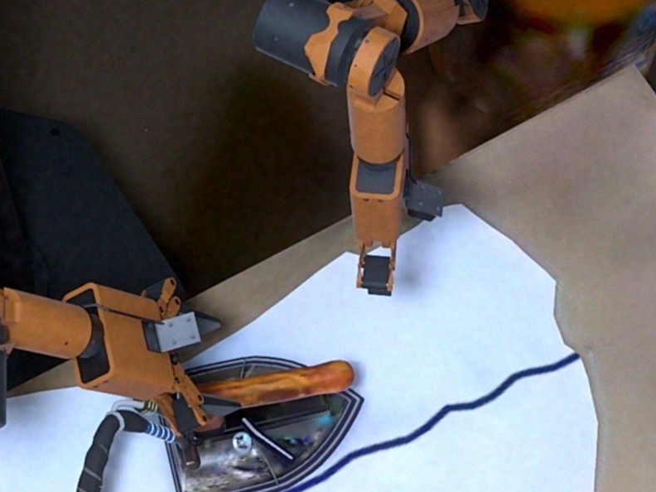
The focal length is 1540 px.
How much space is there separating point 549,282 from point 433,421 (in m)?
0.21

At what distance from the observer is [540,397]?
5.285 feet

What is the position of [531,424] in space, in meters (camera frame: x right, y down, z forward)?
(0.211, 0.185, 1.599)

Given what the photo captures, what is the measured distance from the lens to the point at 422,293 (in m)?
1.66

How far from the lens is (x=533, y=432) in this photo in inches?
62.87

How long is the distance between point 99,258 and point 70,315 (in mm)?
846

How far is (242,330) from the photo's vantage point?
1.63m

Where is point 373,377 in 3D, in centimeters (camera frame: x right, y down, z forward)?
(4.8, 13.8, 161.6)

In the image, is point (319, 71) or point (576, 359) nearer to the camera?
point (319, 71)

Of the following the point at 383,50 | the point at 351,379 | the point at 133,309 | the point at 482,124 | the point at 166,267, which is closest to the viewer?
the point at 383,50

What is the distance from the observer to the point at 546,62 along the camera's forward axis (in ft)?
7.18

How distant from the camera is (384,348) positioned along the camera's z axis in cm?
163.1

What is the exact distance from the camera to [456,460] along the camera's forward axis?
1.58 metres

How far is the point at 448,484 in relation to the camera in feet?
5.15

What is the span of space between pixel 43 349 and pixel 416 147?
1.21m

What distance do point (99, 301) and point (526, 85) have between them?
1.13 metres

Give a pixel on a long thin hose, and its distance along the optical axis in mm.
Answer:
[105, 437], 1397 mm

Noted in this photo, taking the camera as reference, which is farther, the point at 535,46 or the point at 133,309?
the point at 535,46
